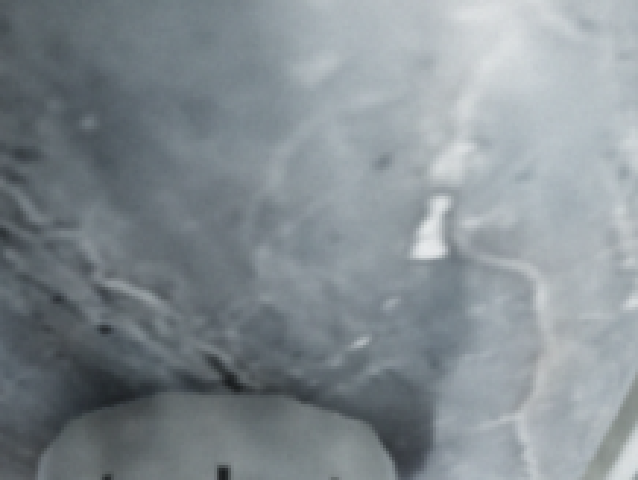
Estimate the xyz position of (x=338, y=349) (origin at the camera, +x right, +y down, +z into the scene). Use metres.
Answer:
(0.003, 0.014, 0.076)

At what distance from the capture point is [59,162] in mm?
52

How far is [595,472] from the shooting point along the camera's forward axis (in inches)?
5.24

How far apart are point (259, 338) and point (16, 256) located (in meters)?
0.031

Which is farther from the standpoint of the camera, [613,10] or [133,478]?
[133,478]

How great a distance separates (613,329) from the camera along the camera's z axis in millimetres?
80

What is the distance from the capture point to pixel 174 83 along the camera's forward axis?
0.048m

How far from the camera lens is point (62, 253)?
0.195 ft

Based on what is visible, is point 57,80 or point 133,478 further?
point 133,478

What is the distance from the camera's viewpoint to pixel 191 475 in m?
0.069

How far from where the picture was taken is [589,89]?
0.052 meters

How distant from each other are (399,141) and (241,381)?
4.2 centimetres

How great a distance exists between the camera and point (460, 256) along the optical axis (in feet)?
0.218

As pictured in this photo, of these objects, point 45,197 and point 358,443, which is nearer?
point 45,197

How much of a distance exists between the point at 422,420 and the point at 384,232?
0.140 feet

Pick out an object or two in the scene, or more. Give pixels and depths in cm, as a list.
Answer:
- light grey notched ring (264,458): 7.3 cm

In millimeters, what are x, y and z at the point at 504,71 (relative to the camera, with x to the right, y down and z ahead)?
(17, -15, 51)
